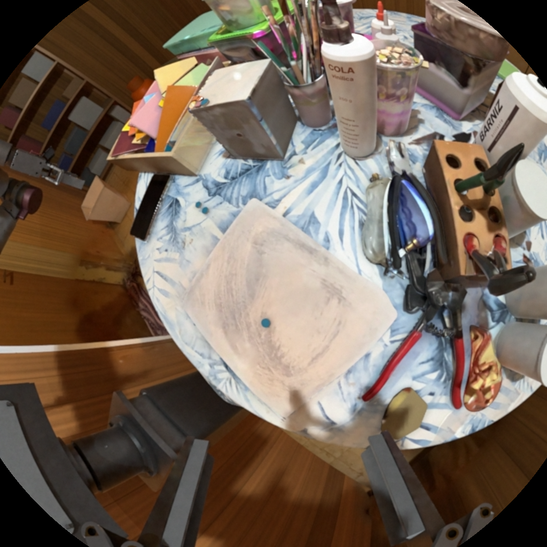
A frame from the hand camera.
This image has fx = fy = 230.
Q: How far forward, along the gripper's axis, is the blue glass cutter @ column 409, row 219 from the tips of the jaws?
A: 0.173 m.
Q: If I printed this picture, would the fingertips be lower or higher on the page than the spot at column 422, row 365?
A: Lower.
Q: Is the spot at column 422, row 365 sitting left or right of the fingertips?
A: Right.
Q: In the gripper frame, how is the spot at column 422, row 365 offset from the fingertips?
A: 0.197 m to the right, 0.063 m down and 0.132 m forward.
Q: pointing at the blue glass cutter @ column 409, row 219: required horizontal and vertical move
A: 0.168 m to the right and 0.129 m up.
